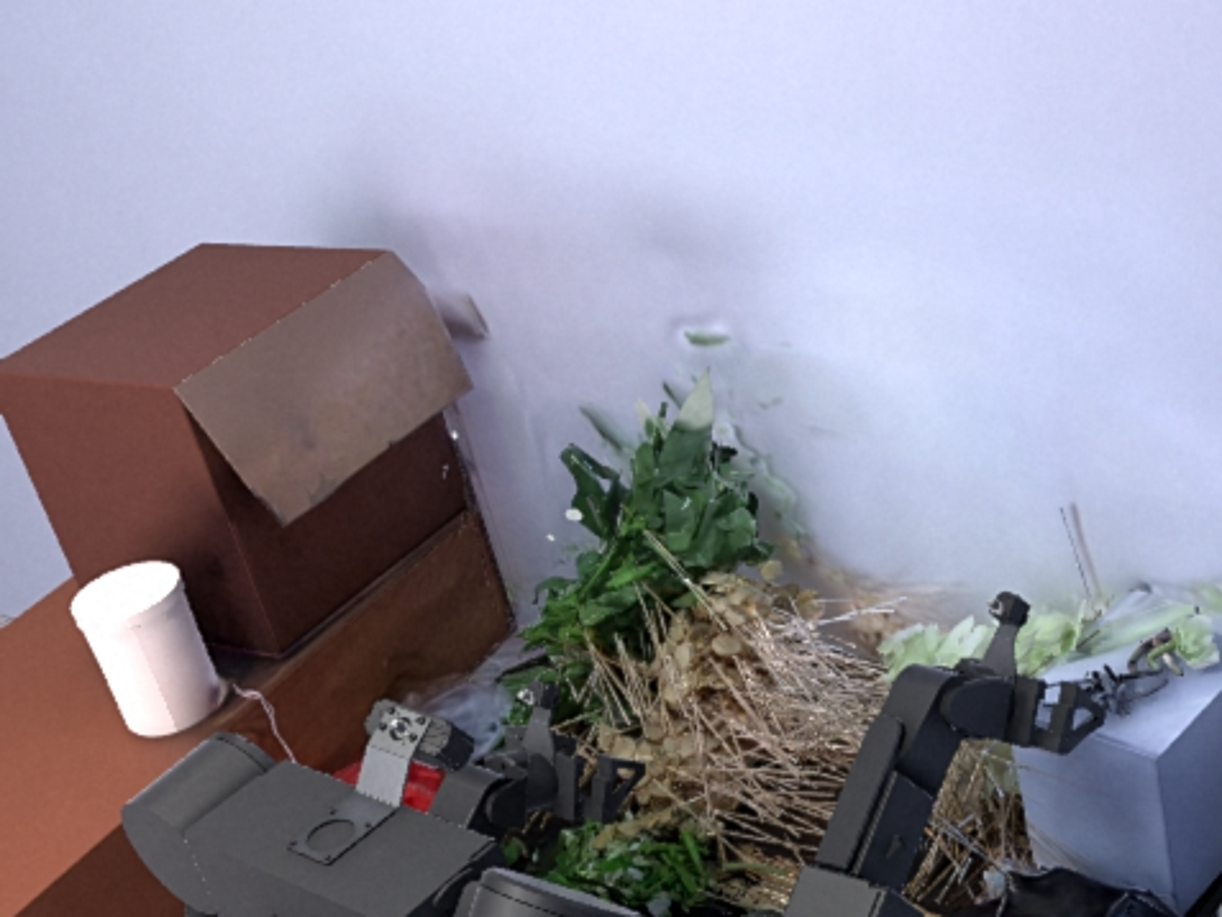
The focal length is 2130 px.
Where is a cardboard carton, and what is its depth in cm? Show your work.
Position in the image: (298, 377)
Edges: (61, 553), (447, 328)
Size in the image = √((447 − 61)² + (553 − 328)²) = 447 px
Real size ≈ 56.1 cm
Depth = focal length × real size / size in the image = 2130 × 56.1 / 447 = 267.3 cm
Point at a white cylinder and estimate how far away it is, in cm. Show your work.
Position in the image: (167, 657)
Edges: (115, 571), (191, 727)
Size in the image = √((191 − 115)² + (727 − 571)²) = 174 px
Real size ≈ 20.3 cm
Depth = focal length × real size / size in the image = 2130 × 20.3 / 174 = 248.5 cm
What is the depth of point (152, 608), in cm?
241.4
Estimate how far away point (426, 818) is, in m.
1.660
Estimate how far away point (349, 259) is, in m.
2.635
